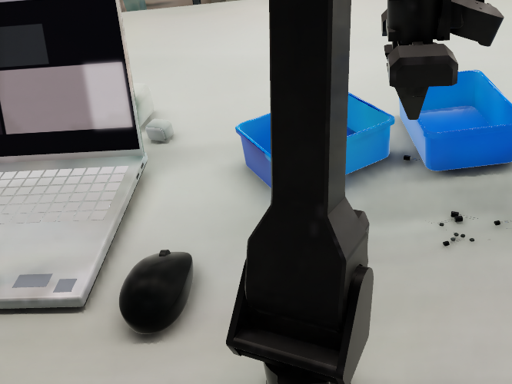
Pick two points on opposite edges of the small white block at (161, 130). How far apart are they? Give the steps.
True span ≈ 4.0 cm
Opposite edges: (145, 130), (173, 130)
Apparent span = 173 − 145 = 28 px
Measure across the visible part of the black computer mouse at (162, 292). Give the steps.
True span ≈ 6.1 cm
Opposite edges: (123, 283), (188, 299)
Apparent span = √((188 − 123)² + (299 − 283)²) = 67 px
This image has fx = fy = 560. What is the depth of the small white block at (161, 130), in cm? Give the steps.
Depth = focal length × true span ÷ apparent span = 560 × 4.0 ÷ 28 = 80.0 cm
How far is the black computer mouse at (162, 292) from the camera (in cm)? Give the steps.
Depth = focal length × true span ÷ apparent span = 560 × 6.1 ÷ 67 = 51.0 cm
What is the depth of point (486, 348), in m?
0.448
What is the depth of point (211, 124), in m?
0.842
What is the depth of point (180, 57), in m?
1.112
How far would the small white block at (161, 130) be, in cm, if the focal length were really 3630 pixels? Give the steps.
Depth = focal length × true span ÷ apparent span = 3630 × 4.0 ÷ 28 = 518.6 cm
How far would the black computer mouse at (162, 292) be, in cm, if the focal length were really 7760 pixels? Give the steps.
Depth = focal length × true span ÷ apparent span = 7760 × 6.1 ÷ 67 = 706.5 cm
